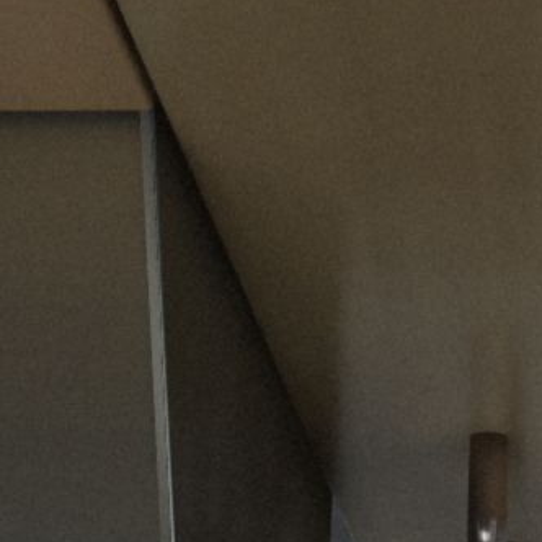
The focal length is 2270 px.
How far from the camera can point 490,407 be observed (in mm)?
448

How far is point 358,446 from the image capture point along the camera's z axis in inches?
18.95

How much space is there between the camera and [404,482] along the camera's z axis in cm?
50.9

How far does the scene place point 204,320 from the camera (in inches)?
14.24

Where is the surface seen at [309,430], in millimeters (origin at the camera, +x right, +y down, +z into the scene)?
(8, 33, 471)

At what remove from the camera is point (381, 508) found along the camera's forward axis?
534 mm

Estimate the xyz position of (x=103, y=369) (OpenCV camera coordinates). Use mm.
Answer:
(-24, 14, 331)

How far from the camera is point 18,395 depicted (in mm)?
334

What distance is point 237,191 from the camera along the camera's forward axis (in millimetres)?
344

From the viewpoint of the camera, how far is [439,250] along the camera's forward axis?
1.194 ft

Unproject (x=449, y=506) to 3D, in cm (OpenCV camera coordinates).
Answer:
(4.2, 5.5, 52.8)

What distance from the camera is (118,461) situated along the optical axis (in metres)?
0.335
